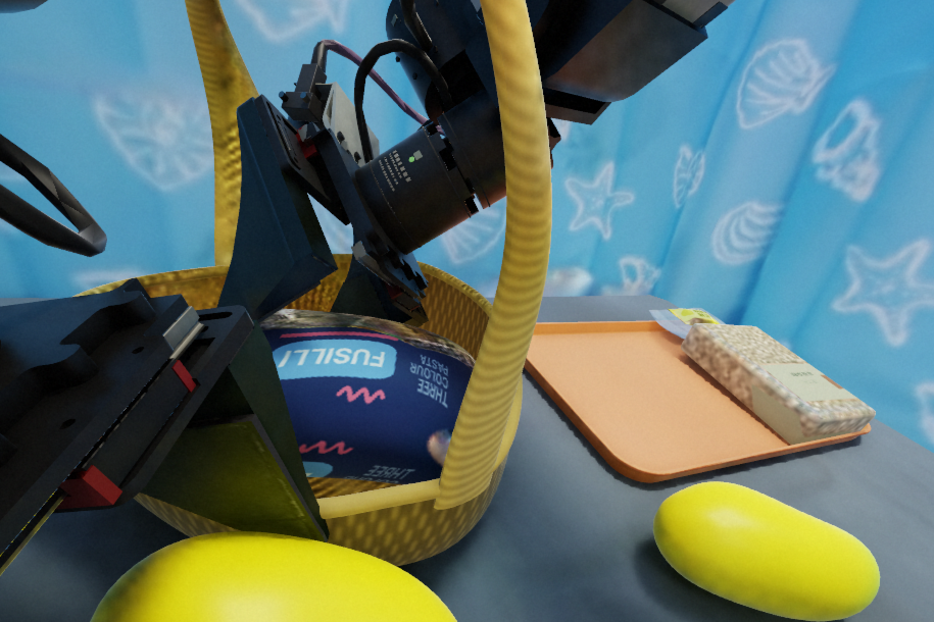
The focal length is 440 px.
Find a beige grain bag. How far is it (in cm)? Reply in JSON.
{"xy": [728, 350], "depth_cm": 42.0}
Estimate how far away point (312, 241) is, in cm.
21.0
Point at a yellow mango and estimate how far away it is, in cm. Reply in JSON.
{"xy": [765, 534], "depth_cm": 21.0}
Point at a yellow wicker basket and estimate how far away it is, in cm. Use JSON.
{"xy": [482, 430], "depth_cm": 16.0}
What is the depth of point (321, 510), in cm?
15.3
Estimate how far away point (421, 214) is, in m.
0.254
